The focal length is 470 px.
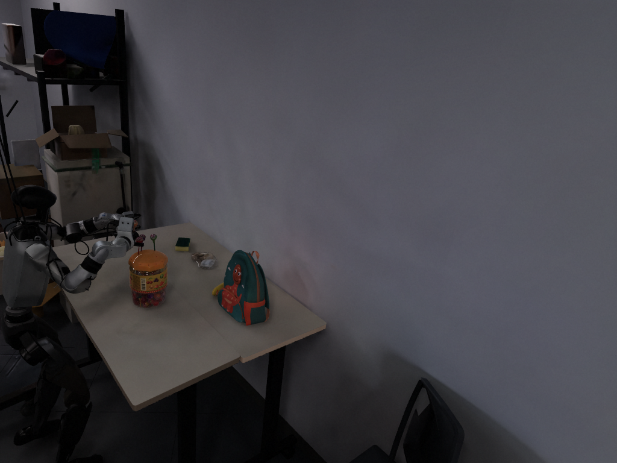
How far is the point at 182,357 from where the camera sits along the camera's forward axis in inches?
66.25

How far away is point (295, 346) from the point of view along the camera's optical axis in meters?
2.203

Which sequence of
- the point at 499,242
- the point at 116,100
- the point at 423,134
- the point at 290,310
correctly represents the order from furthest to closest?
the point at 116,100 → the point at 290,310 → the point at 423,134 → the point at 499,242

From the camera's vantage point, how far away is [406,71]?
145.8 centimetres

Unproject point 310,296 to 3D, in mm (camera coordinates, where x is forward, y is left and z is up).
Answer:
(2043, -9, -287)

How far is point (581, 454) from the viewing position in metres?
1.271

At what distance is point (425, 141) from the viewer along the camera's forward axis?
1454 millimetres

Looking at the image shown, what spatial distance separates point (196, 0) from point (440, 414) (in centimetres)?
212.5

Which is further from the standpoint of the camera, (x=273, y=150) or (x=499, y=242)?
(x=273, y=150)

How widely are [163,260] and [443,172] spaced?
1.148m

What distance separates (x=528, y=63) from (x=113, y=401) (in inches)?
96.92

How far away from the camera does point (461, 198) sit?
4.585ft

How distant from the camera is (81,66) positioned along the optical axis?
2.999 metres

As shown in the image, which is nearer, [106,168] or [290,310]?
[290,310]

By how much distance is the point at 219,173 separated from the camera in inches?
95.70

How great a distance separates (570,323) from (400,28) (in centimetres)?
98.3

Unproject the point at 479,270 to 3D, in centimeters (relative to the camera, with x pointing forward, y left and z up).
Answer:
(139.7, -51.4, -11.8)
